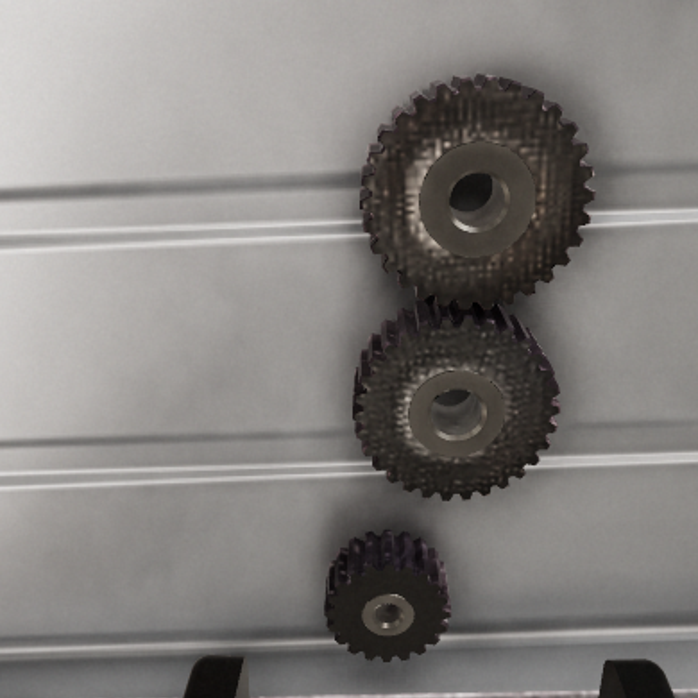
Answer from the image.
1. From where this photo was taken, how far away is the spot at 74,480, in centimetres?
13.2cm
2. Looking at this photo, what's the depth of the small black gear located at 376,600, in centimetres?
12.8cm
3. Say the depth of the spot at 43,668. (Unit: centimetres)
14.6cm
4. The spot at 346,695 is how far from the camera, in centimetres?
13.7cm
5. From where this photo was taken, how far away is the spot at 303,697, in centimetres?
13.7cm
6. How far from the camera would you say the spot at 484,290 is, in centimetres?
10.5cm
